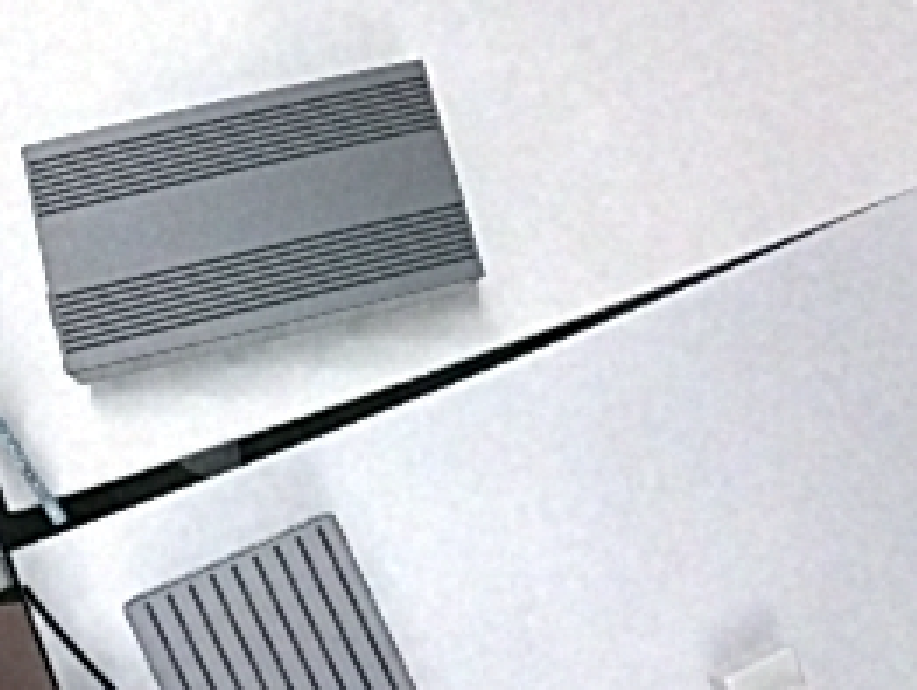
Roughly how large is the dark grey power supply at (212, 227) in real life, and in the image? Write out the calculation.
Physical span ≈ 22.5 cm
Edge pixels: (42, 267), (454, 171)
Span in the image = √((454 - 42)² + (267 - 171)²) = 423 px
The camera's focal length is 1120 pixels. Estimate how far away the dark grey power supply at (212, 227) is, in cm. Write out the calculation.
Distance = focal length · physical span / span in the image = 1120 · 22.5 / 423 = 59.6 cm
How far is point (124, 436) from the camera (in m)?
0.618
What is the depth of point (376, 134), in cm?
59.8
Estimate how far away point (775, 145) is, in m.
0.684
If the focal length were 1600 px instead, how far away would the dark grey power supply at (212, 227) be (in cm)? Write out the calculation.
Distance = focal length · physical span / span in the image = 1600 · 22.5 / 423 = 85.1 cm
